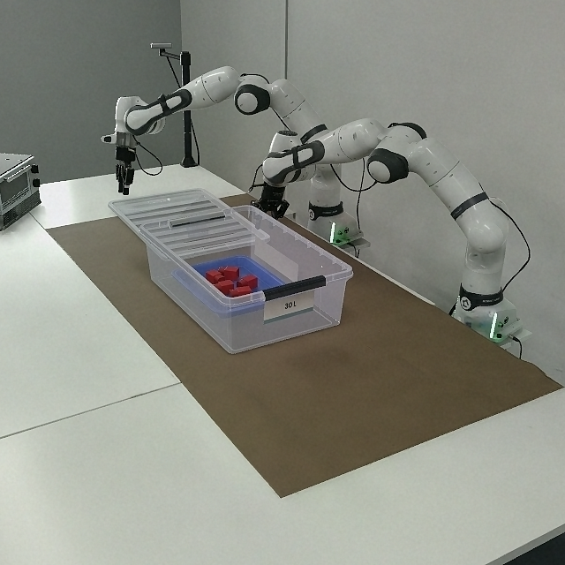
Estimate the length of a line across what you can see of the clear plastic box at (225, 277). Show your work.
Physical size ≈ 47.4 cm
Edges: (166, 294), (326, 251)
Size in the image = √((326 - 166)² + (294 - 251)²) = 166 px
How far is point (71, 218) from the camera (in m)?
2.938
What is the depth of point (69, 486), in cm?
162.8
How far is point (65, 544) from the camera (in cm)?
149.0
